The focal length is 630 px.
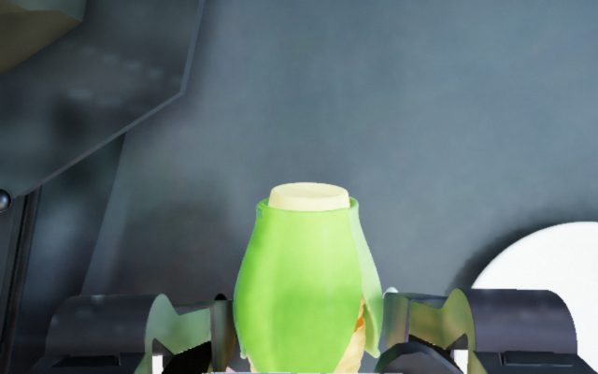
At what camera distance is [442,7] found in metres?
0.244

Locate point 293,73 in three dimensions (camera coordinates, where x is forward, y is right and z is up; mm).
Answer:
(246, -2, 44)

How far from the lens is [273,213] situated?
17.4cm

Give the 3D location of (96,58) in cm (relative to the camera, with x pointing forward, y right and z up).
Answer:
(22.6, -7.2, 4.6)

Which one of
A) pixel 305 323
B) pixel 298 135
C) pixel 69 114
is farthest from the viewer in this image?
pixel 298 135

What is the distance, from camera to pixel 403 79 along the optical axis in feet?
0.807

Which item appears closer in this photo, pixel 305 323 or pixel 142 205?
pixel 305 323

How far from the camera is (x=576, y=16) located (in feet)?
0.799

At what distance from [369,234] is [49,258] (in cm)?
12.8

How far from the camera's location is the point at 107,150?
25.0 centimetres

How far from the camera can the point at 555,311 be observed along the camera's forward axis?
0.121 metres

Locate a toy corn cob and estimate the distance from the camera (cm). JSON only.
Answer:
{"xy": [325, 322], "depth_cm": 16.9}

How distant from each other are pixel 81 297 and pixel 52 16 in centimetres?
11.6

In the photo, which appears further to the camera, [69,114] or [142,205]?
[142,205]

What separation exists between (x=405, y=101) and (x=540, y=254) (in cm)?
7.8

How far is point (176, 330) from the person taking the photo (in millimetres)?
140

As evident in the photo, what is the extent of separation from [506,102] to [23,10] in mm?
174

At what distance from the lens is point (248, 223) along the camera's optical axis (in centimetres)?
25.1
